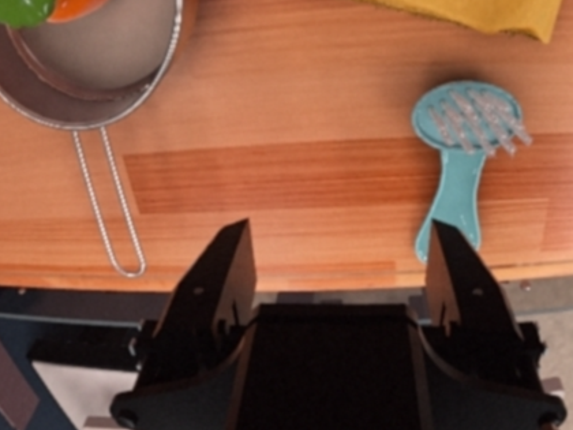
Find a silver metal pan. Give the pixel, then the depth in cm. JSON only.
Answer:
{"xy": [25, 66], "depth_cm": 19.1}

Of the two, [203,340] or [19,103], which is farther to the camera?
[19,103]

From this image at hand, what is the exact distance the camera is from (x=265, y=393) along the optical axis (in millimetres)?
67

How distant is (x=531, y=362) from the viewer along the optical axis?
0.104m

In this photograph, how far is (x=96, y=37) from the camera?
0.614 ft

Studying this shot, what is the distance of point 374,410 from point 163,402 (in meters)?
0.054

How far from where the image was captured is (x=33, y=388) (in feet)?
1.236

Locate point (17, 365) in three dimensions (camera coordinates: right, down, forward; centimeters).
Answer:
(-22.8, 12.5, 36.1)

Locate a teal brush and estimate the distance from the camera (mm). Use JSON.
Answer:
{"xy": [475, 129], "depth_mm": 160}

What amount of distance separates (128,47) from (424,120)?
12.2cm

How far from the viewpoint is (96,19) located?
183mm

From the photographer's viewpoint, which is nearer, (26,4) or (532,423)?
(532,423)

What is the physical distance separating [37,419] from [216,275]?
1.187ft

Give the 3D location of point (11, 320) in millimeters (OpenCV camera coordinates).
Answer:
(-229, 88, 362)

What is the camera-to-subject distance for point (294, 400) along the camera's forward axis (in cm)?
6.5

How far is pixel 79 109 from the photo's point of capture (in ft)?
0.622

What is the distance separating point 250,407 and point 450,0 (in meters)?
0.153

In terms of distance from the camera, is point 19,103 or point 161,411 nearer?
point 161,411

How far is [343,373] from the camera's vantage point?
0.069m
